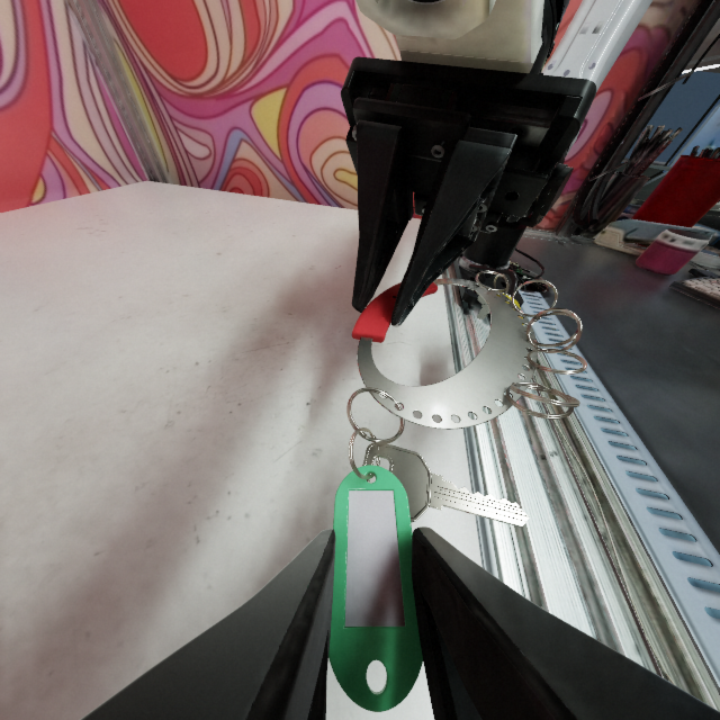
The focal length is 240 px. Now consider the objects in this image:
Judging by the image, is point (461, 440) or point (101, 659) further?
point (461, 440)

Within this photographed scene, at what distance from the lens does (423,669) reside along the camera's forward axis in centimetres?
9.5

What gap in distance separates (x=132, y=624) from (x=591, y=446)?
0.922 ft

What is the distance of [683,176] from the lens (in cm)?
46.3

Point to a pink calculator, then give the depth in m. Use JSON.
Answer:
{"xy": [703, 288], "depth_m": 0.360}

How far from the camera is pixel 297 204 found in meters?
0.54

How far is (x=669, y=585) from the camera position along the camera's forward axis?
12.2 centimetres

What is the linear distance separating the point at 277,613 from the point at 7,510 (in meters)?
0.20

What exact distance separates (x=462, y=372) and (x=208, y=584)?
15.3 centimetres

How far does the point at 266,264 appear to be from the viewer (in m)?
0.32

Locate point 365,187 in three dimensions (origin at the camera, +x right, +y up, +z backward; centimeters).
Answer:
(0.2, 8.0, -10.9)

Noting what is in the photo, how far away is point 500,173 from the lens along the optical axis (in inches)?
3.74

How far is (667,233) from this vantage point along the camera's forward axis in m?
0.40

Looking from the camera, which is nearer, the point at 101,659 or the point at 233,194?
the point at 101,659

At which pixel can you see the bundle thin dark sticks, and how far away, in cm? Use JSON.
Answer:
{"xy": [651, 149], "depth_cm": 44.3}

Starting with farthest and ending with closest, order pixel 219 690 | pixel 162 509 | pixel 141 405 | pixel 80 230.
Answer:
pixel 80 230 → pixel 141 405 → pixel 162 509 → pixel 219 690

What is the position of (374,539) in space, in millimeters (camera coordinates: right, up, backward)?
(4, -51, -67)

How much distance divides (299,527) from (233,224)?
1.573 feet

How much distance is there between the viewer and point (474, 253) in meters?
0.32
